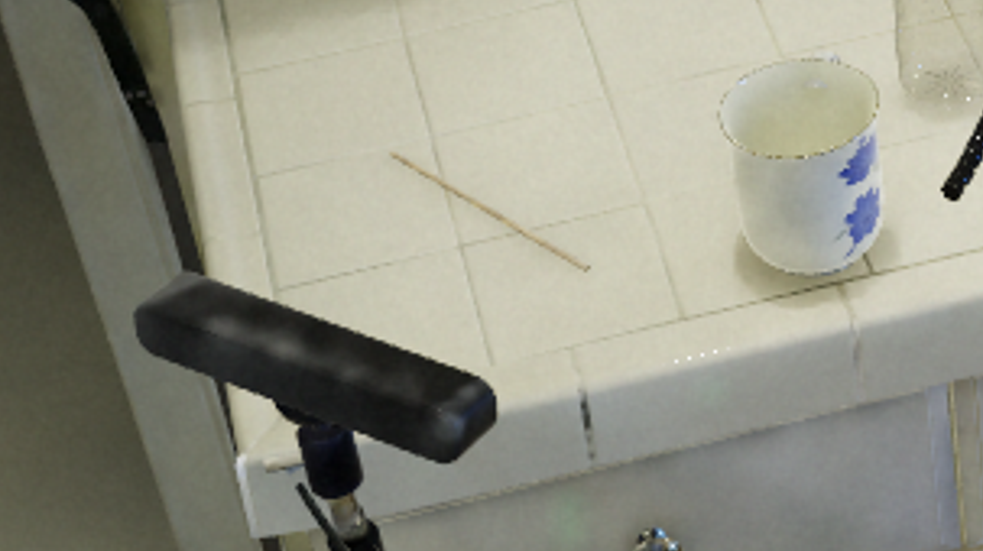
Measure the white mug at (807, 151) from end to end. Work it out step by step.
True size ≈ 12.3 cm
Edges: (789, 62), (833, 274)
Apparent size = √((833 − 789)² + (274 − 62)²) = 217 px
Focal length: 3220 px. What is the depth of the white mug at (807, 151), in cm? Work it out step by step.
Distance from the camera = focal length × true size ÷ apparent size = 3220 × 12.3 ÷ 217 = 182.5 cm
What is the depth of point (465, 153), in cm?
196.3
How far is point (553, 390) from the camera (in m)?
1.796
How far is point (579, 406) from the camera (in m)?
1.800
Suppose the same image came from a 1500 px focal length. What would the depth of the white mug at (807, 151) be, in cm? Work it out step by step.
Distance from the camera = focal length × true size ÷ apparent size = 1500 × 12.3 ÷ 217 = 85.0 cm
